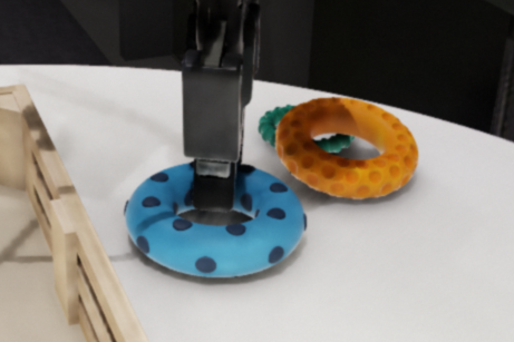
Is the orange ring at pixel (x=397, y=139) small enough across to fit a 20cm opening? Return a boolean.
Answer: true
